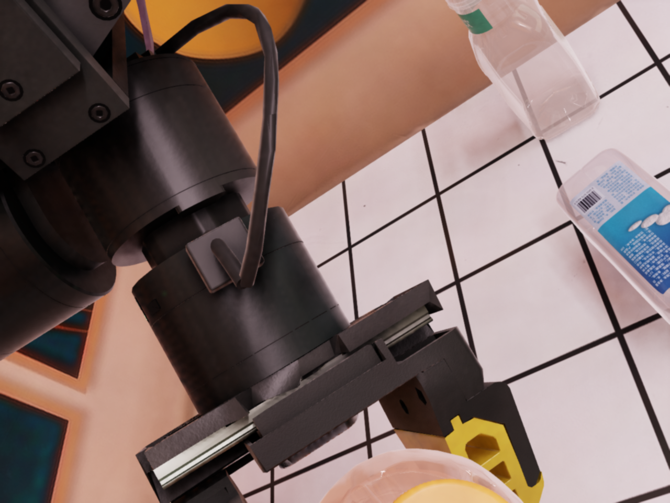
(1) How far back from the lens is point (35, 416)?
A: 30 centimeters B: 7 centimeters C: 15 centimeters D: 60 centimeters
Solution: D: 60 centimeters
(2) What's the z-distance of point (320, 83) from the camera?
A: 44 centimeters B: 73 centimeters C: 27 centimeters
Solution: B: 73 centimeters
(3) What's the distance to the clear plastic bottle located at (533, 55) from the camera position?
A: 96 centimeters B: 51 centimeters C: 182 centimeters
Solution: B: 51 centimeters
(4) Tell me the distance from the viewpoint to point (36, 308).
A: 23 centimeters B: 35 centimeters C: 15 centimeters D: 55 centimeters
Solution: A: 23 centimeters
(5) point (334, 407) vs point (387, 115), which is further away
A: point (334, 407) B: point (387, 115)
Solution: B: point (387, 115)
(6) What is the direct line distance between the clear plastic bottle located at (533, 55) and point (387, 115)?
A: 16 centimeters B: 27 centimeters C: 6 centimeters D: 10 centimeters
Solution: B: 27 centimeters
